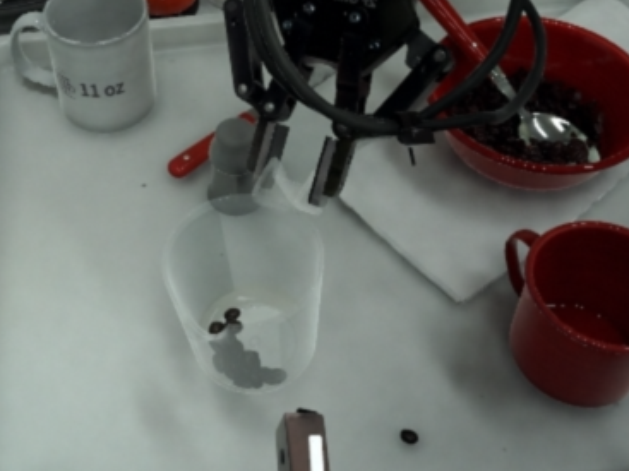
* **required jaw opening for the clear plastic cup at (271, 244):** 8.0 centimetres
* **nearest to cam (the spoon at (441, 4)|the red mug at (578, 280)):** the red mug
* **greater camera distance (the red bowl at (614, 79), the clear plastic cup at (271, 244)):** the red bowl
